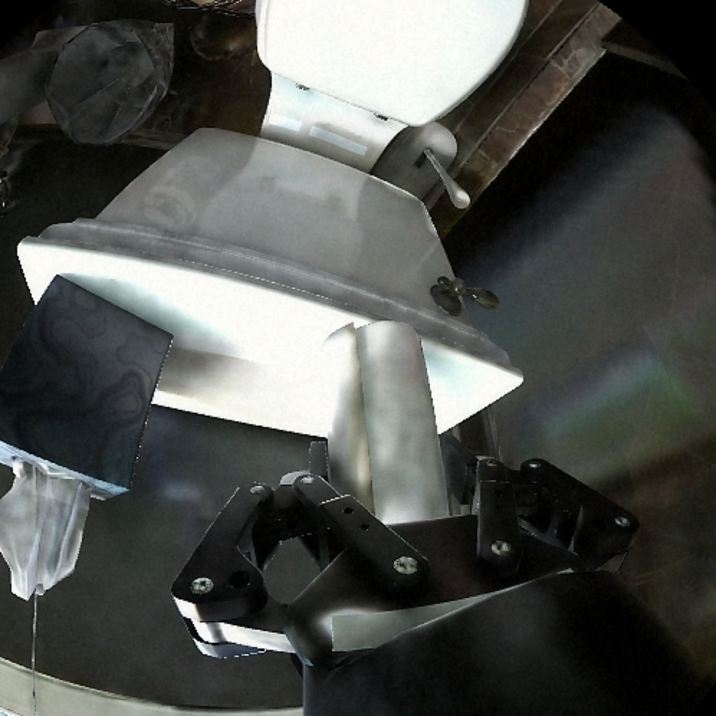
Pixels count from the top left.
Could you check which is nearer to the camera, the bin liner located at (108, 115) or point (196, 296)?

Point (196, 296).

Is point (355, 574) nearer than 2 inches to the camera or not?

No.

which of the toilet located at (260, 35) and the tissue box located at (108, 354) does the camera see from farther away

The toilet.

